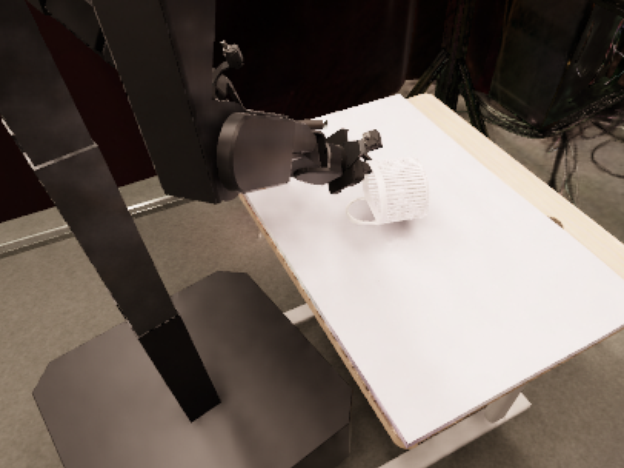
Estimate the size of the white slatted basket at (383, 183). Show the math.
True span ≈ 11.9 cm
Edges: (387, 158), (387, 222)
Apparent span = 222 - 158 = 64 px
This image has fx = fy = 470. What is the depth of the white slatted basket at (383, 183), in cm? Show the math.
Distance = focal length * true span / apparent span = 470 * 11.9 / 64 = 87.4 cm
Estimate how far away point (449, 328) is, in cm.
77.1
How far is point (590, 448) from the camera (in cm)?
128.4
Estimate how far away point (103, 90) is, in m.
1.60
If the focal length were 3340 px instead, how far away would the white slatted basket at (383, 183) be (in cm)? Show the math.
Distance = focal length * true span / apparent span = 3340 * 11.9 / 64 = 621.0 cm
